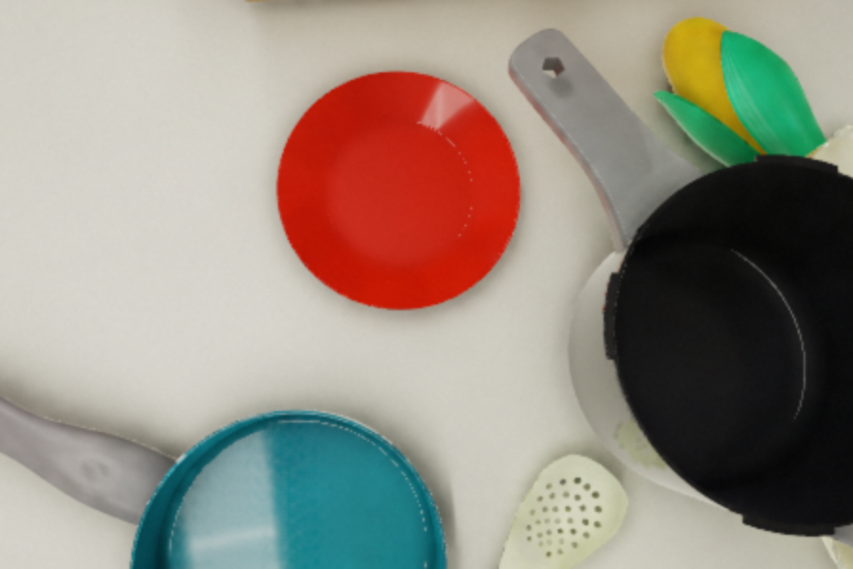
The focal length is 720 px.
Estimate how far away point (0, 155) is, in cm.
29.0
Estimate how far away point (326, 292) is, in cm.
29.6
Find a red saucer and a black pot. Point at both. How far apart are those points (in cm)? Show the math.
Red saucer: at (416, 223), depth ≈ 29.9 cm
Black pot: at (735, 299), depth ≈ 30.4 cm
Gap across the image ≈ 13.9 cm
Depth gap = 30.4 − 29.9 = 0.5 cm
Straight-line distance = √(gap across the image² + depth gap²) = √(13.9² + 0.5²) = 13.9 cm
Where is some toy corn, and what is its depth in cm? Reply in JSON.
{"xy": [716, 94], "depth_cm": 28.3}
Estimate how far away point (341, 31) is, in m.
0.308
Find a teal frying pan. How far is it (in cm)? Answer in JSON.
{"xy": [219, 552], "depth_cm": 28.0}
